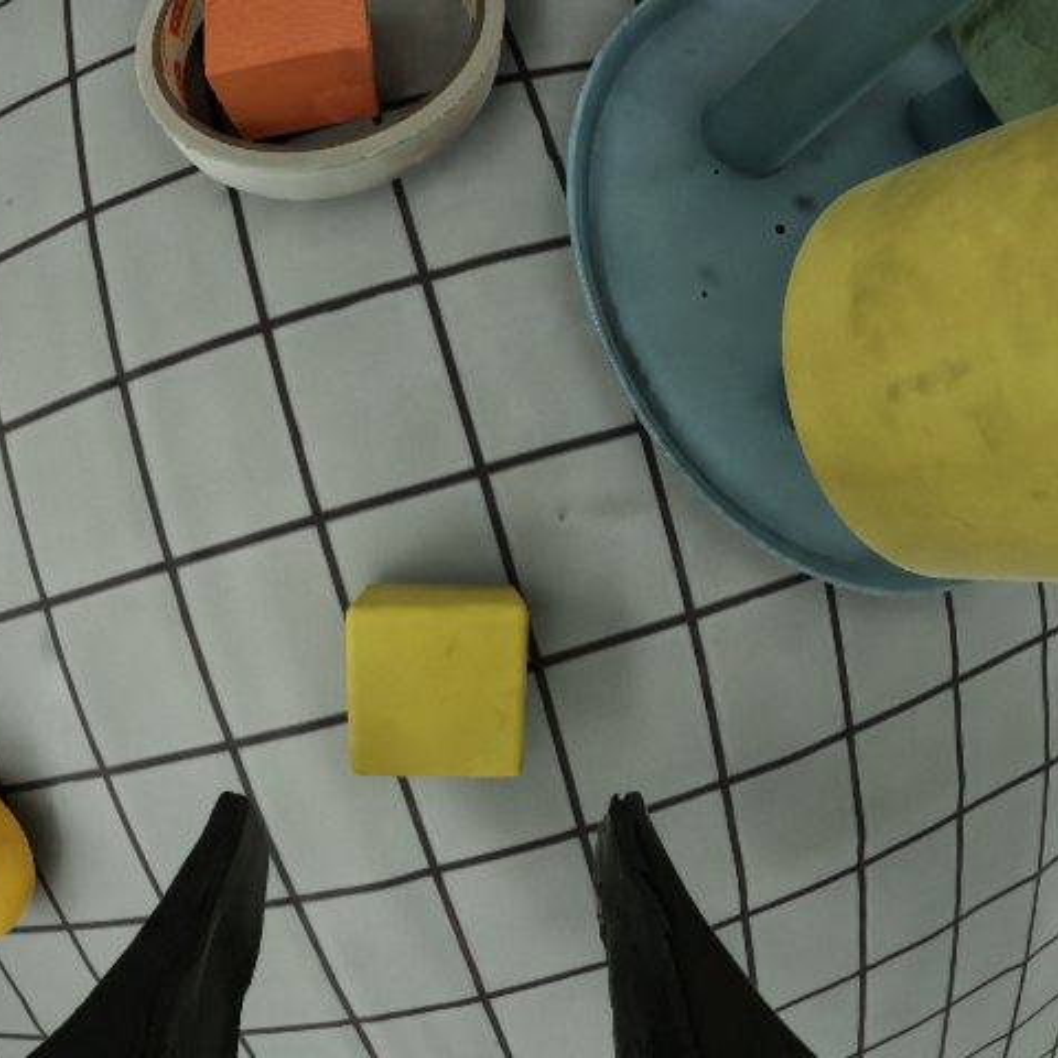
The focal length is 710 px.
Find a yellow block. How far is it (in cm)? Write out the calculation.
Position in the image: (466, 666)
Opposite edges: (346, 679), (526, 679)
Apparent size = 526 - 346 = 180 px
True size ≈ 3.3 cm
Distance from the camera = focal length · true size / apparent size = 710 · 3.3 / 180 = 13.0 cm
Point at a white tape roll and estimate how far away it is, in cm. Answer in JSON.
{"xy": [384, 144], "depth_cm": 13.7}
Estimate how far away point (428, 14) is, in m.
0.151
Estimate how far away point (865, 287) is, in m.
0.083
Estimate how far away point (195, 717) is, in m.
0.164
